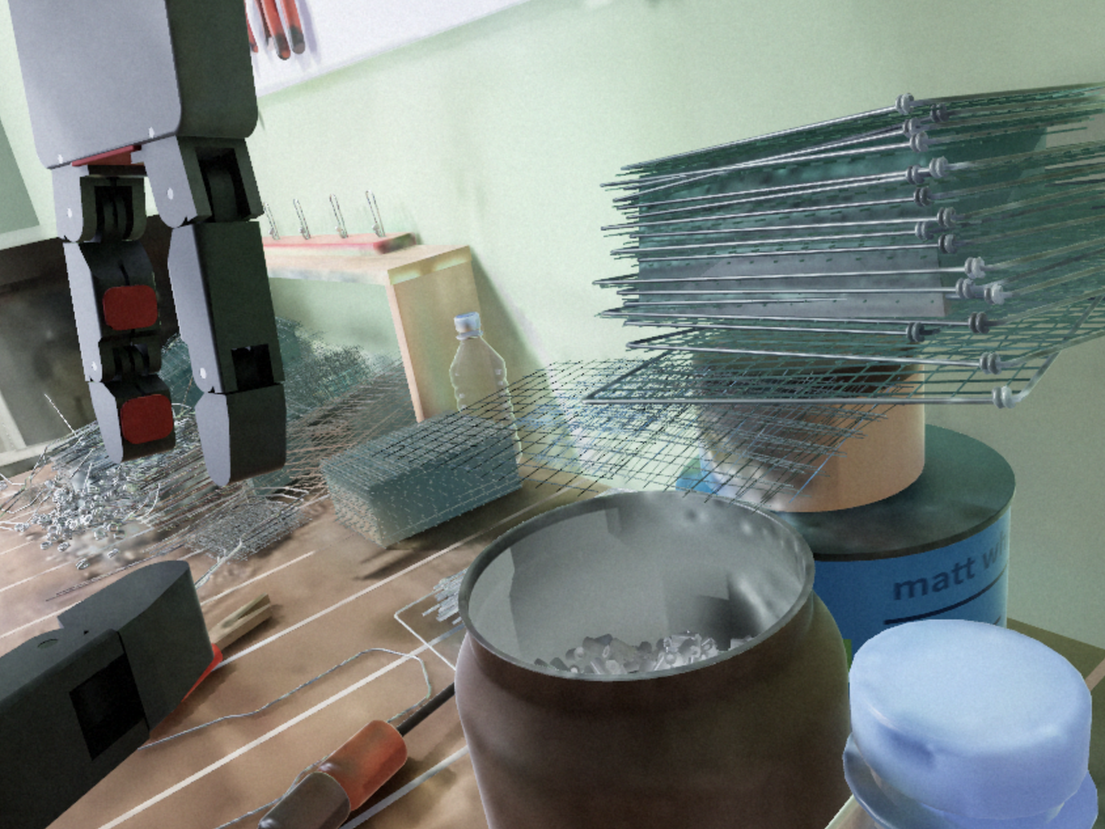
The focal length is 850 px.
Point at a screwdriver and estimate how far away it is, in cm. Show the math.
Location: (296, 828)
Edge pixels: (340, 746), (380, 787)
Apparent span = √((380 - 340)² + (787 - 746)²) = 57 px
True span ≈ 2.6 cm
Distance = focal length · true span / apparent span = 850 · 2.6 / 57 = 38.8 cm
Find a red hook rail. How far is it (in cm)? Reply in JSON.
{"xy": [278, 248], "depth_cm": 95.3}
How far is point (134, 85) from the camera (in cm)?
44.3
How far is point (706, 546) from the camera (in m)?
0.36
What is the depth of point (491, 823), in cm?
30.8
